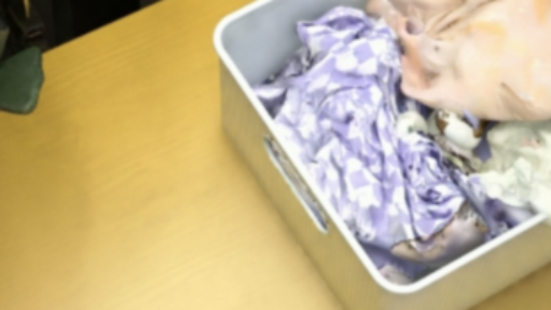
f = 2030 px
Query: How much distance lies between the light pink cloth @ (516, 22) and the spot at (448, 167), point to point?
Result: 0.14 m
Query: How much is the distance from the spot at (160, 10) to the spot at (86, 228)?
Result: 0.23 m
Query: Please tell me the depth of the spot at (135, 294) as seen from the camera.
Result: 1.76 m
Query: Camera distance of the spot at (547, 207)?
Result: 1.64 m
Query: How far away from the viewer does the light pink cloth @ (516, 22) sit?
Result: 1.70 m
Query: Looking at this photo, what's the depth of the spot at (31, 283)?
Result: 1.76 m
